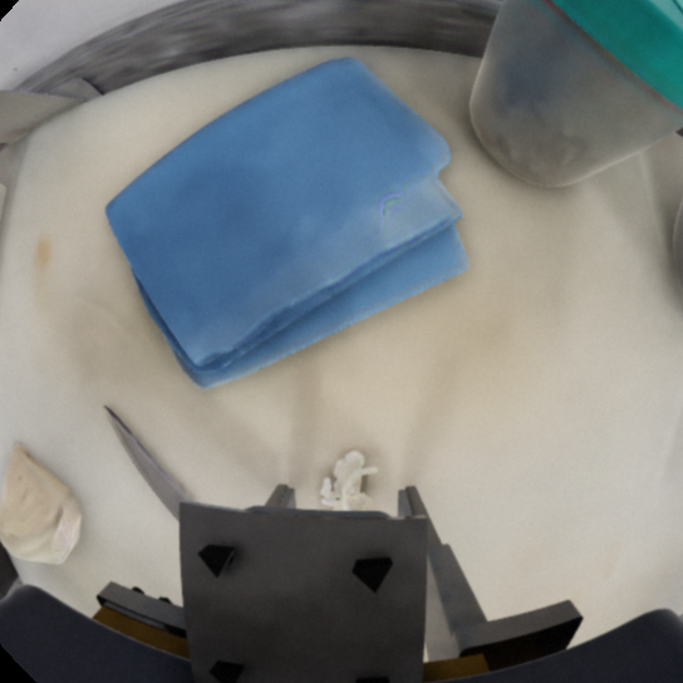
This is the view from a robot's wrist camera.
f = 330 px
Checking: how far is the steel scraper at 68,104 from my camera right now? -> It's 5.4 inches away.
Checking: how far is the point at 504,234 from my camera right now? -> It's 5.3 inches away.
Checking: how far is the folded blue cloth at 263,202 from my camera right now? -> It's 5.0 inches away.
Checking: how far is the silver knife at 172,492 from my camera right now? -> It's 5.7 inches away.
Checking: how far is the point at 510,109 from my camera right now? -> It's 3.6 inches away.
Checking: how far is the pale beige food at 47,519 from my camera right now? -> It's 5.1 inches away.
